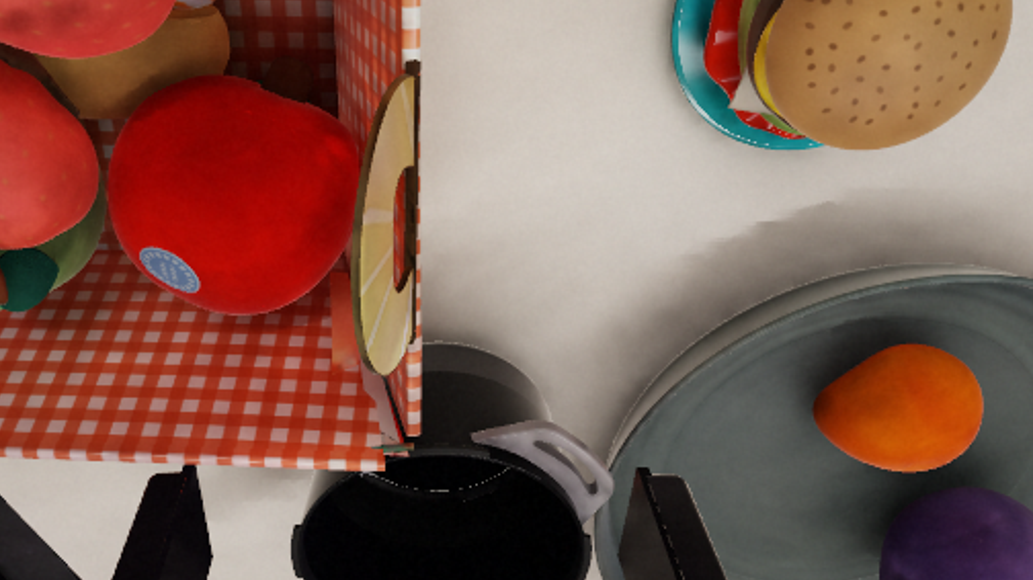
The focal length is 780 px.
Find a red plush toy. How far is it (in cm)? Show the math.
Location: (212, 160)
Opposite edges: (113, 222), (358, 164)
Size in pixels = √((358 − 113)² + (222 − 164)²) = 252 px
Physical size ≈ 7.8 cm
Depth = focal length × physical size / size in pixels = 780 × 7.8 / 252 = 24.1 cm
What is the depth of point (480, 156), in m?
0.308
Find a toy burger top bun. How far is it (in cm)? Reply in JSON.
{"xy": [900, 19], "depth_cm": 21.3}
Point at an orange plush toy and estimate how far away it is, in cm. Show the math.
Location: (919, 433)
Opposite edges: (844, 452), (969, 369)
Size in pixels = √((969 − 844)² + (452 − 369)²) = 150 px
Physical size ≈ 5.8 cm
Depth = focal length × physical size / size in pixels = 780 × 5.8 / 150 = 30.2 cm
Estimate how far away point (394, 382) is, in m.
0.263
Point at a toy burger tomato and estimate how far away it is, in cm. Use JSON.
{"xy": [730, 74], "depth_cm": 26.7}
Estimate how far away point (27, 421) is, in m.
0.264
